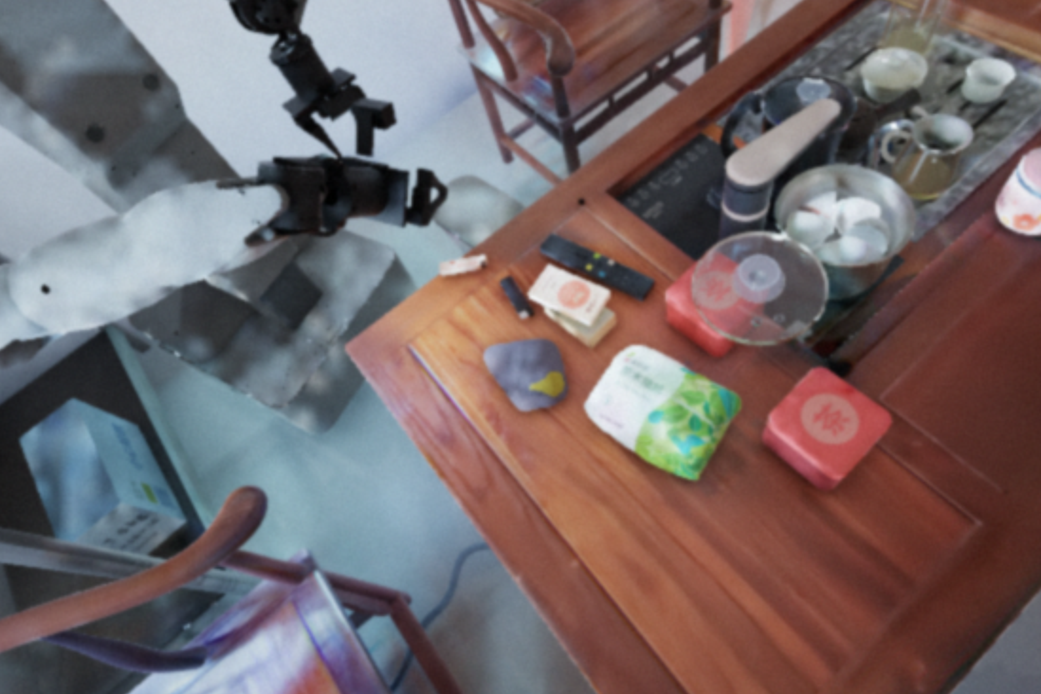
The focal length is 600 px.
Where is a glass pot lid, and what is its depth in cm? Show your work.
Location: (767, 279)
Edge pixels: (692, 288), (828, 288)
Apparent size = 828 - 692 = 136 px
True size ≈ 15.5 cm
Distance = focal length · true size / apparent size = 600 · 15.5 / 136 = 68.4 cm
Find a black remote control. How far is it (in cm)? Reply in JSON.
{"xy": [636, 283], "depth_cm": 82.7}
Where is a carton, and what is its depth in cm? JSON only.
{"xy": [114, 469], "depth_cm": 131.5}
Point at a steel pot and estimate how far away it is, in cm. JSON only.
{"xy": [840, 175], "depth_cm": 79.5}
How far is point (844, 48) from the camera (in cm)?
104.4
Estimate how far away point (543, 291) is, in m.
0.822
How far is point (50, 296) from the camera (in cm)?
61.9
